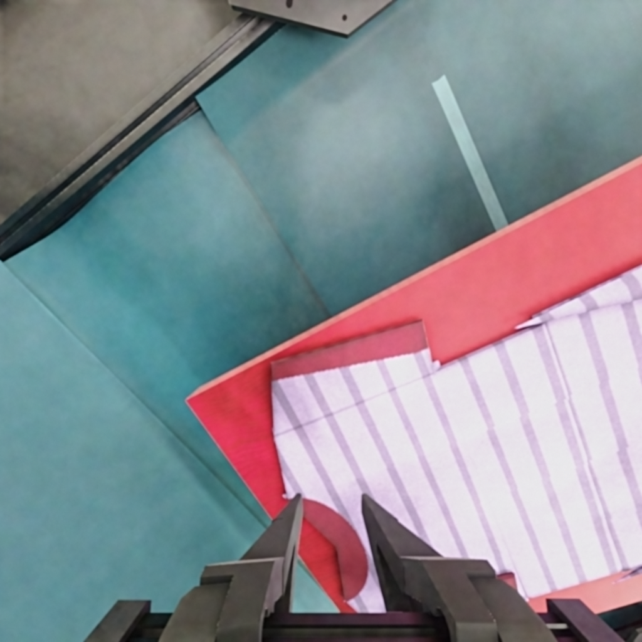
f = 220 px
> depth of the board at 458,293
15.1 cm.
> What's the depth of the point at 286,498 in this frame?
18.7 cm.
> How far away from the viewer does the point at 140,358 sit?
25.5 cm.
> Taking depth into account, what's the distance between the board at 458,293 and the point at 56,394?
35.1 cm.
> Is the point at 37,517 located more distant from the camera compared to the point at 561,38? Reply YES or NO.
NO.
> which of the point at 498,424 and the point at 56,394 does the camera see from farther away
The point at 56,394.
